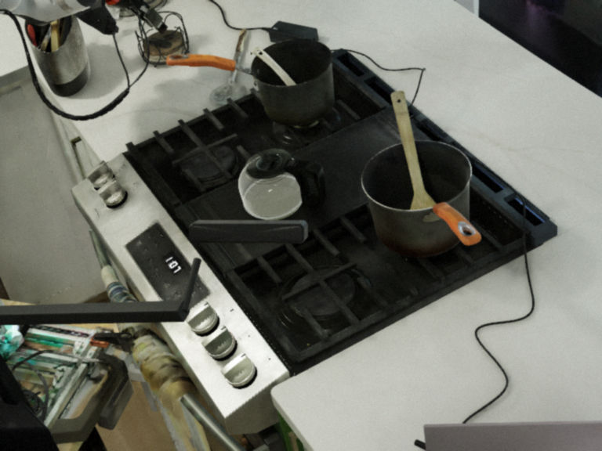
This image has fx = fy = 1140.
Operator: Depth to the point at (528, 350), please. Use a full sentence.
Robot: The scene depth at the point at (528, 350) is 6.1 feet.
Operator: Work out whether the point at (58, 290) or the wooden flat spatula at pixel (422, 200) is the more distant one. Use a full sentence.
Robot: From the camera's viewpoint, the farther of the point at (58, 290) and the wooden flat spatula at pixel (422, 200) is the point at (58, 290).
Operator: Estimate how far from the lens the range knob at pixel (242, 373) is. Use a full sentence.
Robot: The photo places the range knob at pixel (242, 373) at a depth of 6.3 feet.
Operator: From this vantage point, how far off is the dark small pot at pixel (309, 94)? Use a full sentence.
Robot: Seen from the camera, the dark small pot at pixel (309, 94) lies at a depth of 7.6 feet.
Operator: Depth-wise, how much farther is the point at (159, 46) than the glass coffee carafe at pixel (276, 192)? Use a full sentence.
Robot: Along the optical axis, the point at (159, 46) lies beyond the glass coffee carafe at pixel (276, 192) by 1.9 feet.
